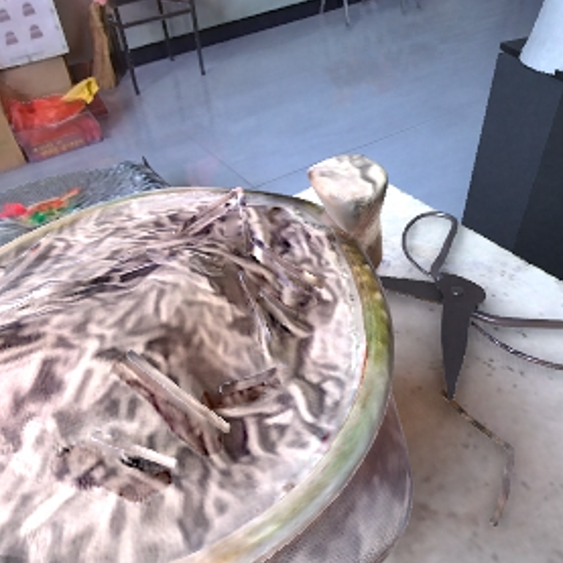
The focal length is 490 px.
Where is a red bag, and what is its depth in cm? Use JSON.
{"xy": [35, 118], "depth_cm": 199.7}
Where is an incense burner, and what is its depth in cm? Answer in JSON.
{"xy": [155, 344], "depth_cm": 14.0}
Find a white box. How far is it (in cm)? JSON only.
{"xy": [21, 11], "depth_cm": 194.7}
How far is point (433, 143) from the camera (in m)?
1.576
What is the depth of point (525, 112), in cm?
65.1
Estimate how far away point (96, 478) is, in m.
0.124
